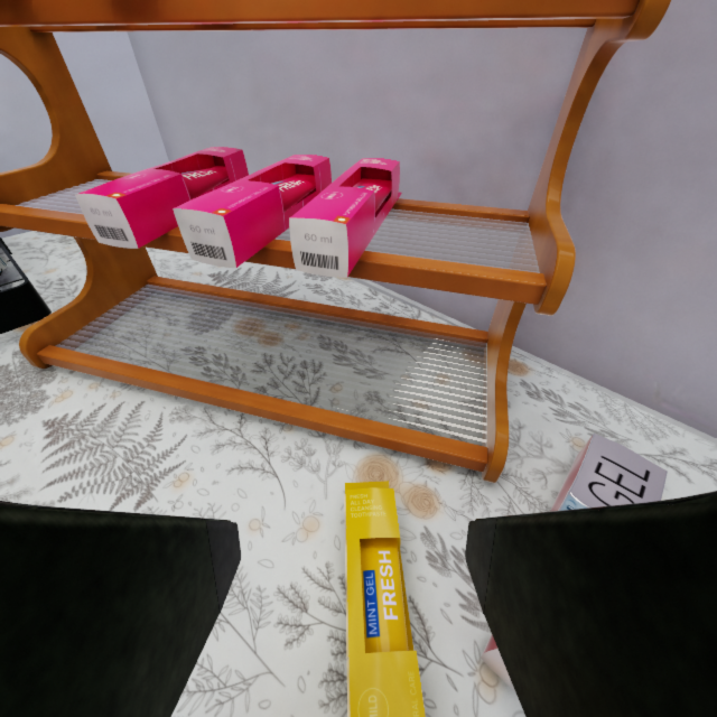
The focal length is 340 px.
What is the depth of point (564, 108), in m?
0.25
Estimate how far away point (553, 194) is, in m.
0.25
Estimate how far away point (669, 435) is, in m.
0.32
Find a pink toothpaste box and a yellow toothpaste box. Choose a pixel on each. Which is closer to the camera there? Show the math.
Pink toothpaste box: at (324, 249), depth ~ 20.1 cm
Yellow toothpaste box: at (392, 680), depth ~ 16.7 cm
Comparison: 16.7 < 20.1
Answer: yellow toothpaste box
